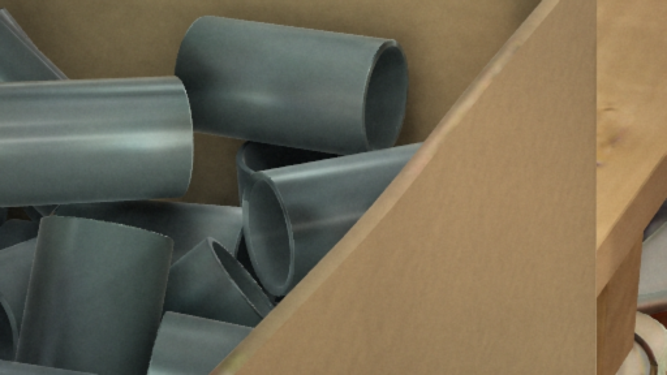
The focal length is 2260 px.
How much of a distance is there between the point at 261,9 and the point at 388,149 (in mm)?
58

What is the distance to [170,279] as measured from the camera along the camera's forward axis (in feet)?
1.58

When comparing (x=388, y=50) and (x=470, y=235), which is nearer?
(x=470, y=235)

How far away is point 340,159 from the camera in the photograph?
501mm

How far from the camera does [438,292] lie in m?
0.43

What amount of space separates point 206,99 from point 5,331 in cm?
7.1

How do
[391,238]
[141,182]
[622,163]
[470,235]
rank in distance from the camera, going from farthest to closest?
[622,163]
[141,182]
[470,235]
[391,238]

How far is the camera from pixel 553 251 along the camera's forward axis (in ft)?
1.65

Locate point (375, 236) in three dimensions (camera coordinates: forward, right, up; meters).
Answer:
(0.395, 0.007, -0.009)

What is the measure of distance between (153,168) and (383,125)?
60 millimetres

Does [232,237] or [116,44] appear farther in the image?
[116,44]

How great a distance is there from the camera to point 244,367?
35.4 centimetres

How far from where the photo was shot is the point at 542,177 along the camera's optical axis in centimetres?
48.7

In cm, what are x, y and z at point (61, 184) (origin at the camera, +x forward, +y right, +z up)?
(49.9, -6.0, 0.1)

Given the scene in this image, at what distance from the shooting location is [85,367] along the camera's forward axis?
45.0cm

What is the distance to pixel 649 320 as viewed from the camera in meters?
1.84

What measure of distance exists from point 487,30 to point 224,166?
84 millimetres
